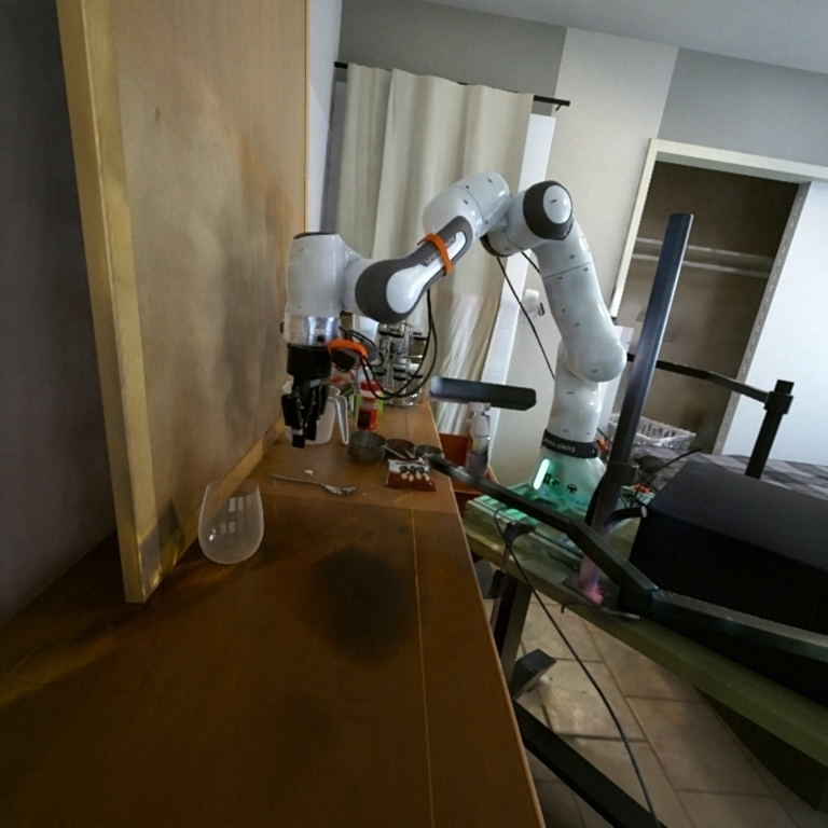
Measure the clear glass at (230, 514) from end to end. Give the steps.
Real span ≈ 11.0 cm
Endpoints: (230, 477), (230, 563)
Span in the image = 563 - 477 = 86 px
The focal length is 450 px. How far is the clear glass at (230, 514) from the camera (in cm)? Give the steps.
Distance from the camera = focal length · real span / span in the image = 450 · 11.0 / 86 = 57.6 cm
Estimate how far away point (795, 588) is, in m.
0.621
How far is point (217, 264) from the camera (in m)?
0.647
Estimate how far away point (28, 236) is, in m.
0.466
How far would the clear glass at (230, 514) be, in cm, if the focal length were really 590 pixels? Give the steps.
Distance from the camera = focal length · real span / span in the image = 590 · 11.0 / 86 = 75.5 cm
